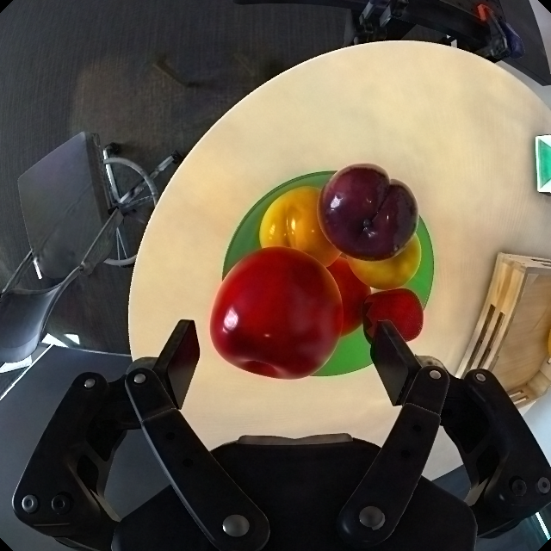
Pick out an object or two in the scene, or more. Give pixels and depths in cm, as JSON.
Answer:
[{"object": "chair", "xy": [53, 188], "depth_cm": 62.1}, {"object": "dark purple plum toy", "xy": [360, 209], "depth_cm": 11.2}, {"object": "large red fruit toy", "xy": [287, 294], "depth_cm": 12.4}]

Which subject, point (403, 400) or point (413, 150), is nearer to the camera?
point (403, 400)

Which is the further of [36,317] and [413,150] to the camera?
[36,317]

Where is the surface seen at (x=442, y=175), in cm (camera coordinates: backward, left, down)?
(-22.0, -17.4, -10.4)

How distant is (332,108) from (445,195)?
14.7cm

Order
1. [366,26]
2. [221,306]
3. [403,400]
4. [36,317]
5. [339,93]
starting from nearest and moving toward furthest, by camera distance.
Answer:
[403,400], [221,306], [339,93], [366,26], [36,317]

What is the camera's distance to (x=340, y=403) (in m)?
0.327

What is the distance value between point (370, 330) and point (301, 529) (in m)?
0.143

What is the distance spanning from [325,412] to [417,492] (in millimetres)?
330

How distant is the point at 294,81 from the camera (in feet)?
0.631

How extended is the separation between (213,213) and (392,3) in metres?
0.353

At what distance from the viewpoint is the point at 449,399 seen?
0.069 metres

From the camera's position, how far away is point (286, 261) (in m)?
0.135

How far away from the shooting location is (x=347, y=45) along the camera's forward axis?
0.946 feet

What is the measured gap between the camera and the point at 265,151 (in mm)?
217

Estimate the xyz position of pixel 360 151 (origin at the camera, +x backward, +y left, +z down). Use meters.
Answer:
(-0.216, -0.079, -0.114)

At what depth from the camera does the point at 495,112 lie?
187mm

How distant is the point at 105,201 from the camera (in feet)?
2.222
